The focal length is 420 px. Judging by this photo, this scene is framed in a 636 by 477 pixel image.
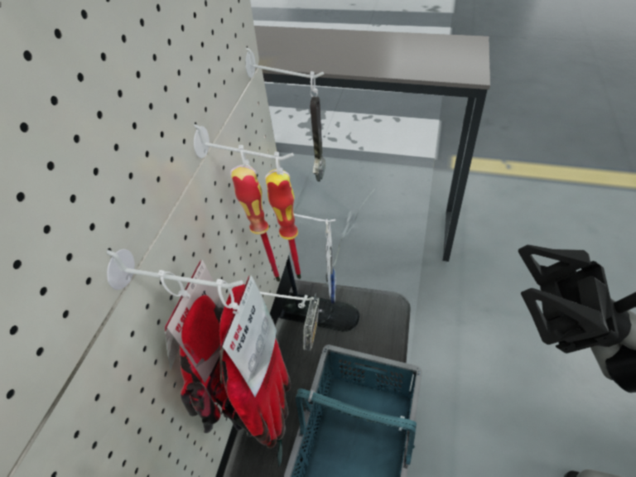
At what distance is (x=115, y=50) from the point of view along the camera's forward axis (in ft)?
1.04

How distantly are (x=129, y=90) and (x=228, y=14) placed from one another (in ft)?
0.71

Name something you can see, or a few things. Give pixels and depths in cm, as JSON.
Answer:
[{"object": "flat package", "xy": [330, 267], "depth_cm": 88.9}, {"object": "small clear pack", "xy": [308, 330], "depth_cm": 68.8}, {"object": "adjustable wrench", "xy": [317, 151], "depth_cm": 64.6}, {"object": "blue basket", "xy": [370, 432], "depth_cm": 89.6}]

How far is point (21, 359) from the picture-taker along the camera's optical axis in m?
0.27

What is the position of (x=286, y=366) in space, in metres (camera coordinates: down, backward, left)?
(0.304, -1.010, 0.074)

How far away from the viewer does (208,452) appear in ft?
1.92

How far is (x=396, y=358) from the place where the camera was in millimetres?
1003

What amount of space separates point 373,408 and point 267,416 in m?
0.52

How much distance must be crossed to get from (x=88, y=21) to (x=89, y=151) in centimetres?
8.7

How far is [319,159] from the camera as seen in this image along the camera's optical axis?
26.12 inches

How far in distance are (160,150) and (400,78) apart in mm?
1237

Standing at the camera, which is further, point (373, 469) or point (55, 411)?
point (373, 469)

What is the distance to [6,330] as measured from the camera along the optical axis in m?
0.26

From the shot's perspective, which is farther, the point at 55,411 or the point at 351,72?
the point at 351,72

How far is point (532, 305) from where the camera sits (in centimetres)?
46.8

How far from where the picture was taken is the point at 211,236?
1.692ft

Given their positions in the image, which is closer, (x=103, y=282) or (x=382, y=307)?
(x=103, y=282)

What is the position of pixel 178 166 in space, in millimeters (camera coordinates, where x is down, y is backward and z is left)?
(-72, -425, 140)
